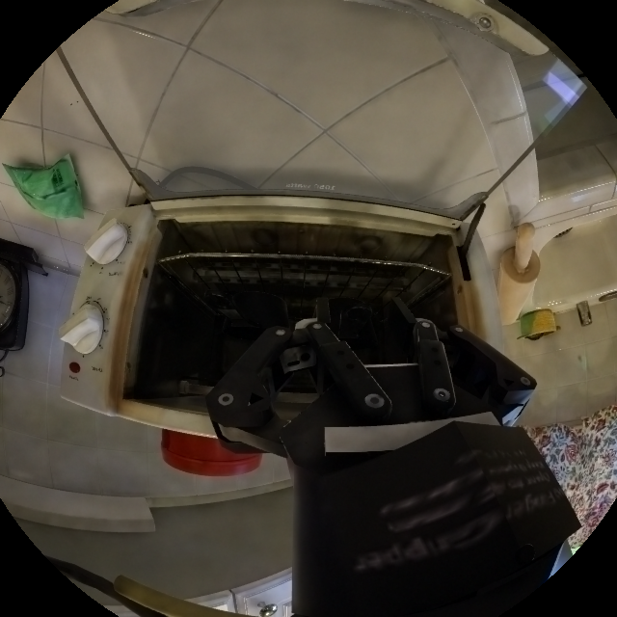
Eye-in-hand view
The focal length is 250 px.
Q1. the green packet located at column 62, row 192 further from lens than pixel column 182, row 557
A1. no

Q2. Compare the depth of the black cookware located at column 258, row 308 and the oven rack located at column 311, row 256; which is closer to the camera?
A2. the oven rack

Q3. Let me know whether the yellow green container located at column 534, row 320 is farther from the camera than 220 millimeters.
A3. yes

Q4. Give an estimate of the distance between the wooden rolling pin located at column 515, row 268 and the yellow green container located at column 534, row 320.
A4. 427 millimeters

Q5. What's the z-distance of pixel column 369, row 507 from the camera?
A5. 34 millimeters

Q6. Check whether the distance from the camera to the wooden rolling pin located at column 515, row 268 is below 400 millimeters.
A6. yes

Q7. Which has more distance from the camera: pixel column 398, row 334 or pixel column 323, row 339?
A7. pixel column 398, row 334

